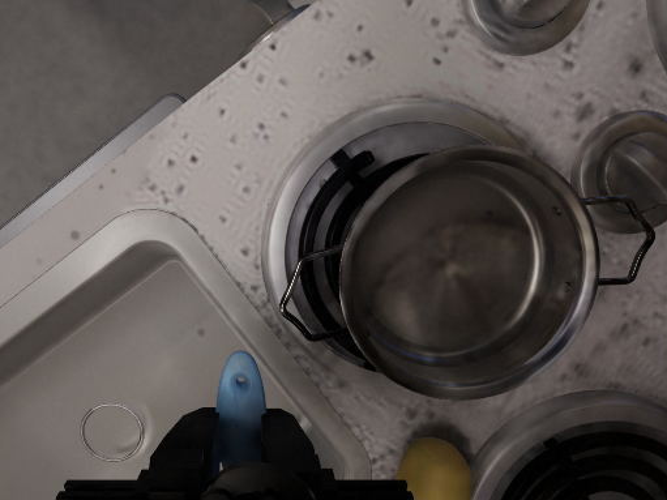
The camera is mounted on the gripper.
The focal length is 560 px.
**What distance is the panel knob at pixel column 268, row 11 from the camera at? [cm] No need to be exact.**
~27cm

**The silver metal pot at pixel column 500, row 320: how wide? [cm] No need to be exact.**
~10cm

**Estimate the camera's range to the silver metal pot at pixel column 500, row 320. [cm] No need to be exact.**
~25cm

